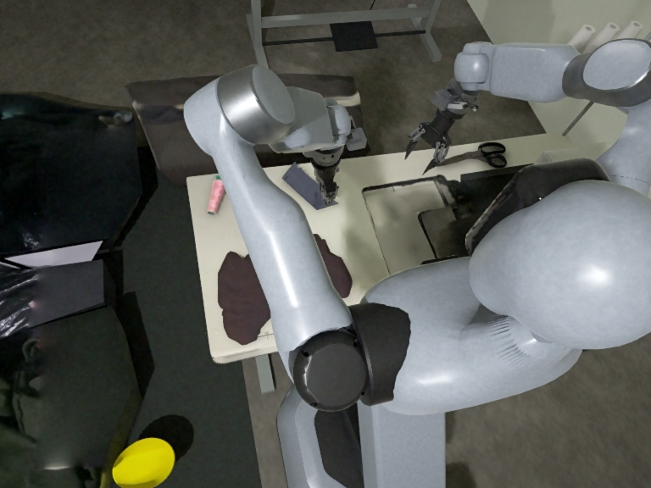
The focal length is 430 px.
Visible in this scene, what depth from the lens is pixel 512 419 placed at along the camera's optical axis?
1.731 meters

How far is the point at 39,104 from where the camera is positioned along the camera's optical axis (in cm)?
191.2

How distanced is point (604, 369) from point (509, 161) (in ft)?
3.773

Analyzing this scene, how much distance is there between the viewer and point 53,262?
1525 millimetres

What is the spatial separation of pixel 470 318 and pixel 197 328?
56.91 inches

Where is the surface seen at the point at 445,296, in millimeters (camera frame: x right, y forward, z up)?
(159, 571, -70)

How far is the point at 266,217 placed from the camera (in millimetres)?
524

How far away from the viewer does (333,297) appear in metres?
0.549

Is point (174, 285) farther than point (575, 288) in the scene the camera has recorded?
Yes

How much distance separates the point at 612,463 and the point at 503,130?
170.6cm

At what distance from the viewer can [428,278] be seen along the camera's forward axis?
1.970 ft

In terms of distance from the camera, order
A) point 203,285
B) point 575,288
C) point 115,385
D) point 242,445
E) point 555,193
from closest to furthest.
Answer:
1. point 575,288
2. point 555,193
3. point 203,285
4. point 115,385
5. point 242,445

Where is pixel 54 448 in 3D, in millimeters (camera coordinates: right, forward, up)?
(-824, 1310, -622)

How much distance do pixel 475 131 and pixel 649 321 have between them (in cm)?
229.8

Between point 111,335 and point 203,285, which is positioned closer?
point 203,285

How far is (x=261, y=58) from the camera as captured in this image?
97.21 inches

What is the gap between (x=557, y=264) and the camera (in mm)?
339
